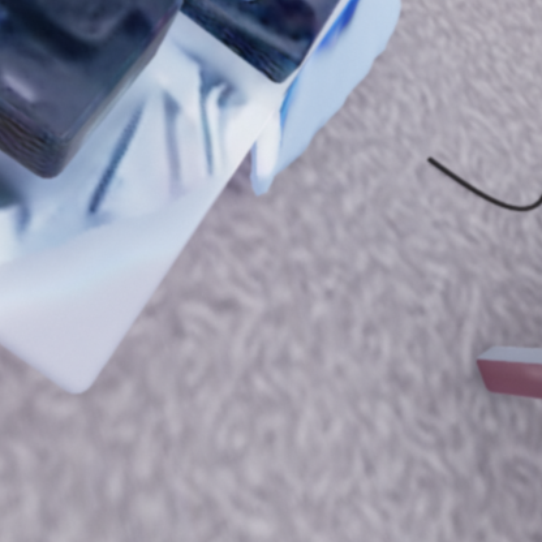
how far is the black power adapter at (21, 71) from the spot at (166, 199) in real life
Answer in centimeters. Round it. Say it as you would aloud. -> Eight centimetres
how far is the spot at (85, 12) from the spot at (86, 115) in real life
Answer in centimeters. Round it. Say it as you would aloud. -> Three centimetres
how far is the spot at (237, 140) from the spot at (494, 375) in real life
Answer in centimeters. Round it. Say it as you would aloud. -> Thirty-seven centimetres
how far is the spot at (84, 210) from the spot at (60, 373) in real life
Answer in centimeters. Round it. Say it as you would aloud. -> Five centimetres
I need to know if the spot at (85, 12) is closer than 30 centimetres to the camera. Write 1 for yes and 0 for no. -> 1
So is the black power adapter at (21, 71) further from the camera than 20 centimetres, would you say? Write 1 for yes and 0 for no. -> 0
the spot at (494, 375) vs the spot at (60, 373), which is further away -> The spot at (494, 375)
